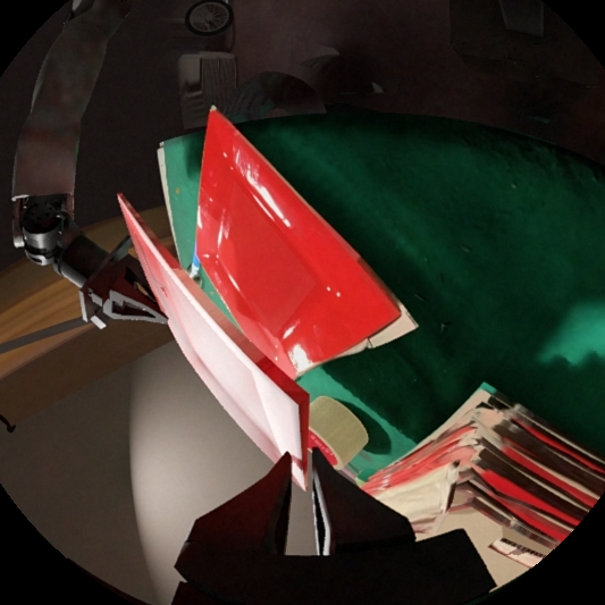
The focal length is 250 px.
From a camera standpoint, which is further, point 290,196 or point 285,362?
point 285,362

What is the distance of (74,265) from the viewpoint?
203mm

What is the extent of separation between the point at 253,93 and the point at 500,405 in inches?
34.84

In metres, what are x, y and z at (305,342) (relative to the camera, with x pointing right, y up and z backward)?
(0.003, -0.039, -0.246)

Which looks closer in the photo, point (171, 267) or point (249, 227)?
point (171, 267)

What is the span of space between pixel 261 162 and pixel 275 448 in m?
0.255

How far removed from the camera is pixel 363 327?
6.64 inches

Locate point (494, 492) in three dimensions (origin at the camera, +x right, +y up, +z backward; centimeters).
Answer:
(8.9, -9.3, -7.1)

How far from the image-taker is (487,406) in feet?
0.338

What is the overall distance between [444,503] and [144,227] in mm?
195

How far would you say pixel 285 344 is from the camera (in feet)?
0.970

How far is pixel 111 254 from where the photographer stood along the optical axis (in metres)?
0.230

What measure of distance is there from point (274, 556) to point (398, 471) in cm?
19.7

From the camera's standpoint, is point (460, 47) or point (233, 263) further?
point (460, 47)

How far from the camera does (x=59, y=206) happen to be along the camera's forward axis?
20.1 cm

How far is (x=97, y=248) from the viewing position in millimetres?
225

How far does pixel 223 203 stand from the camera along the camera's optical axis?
10.50 inches
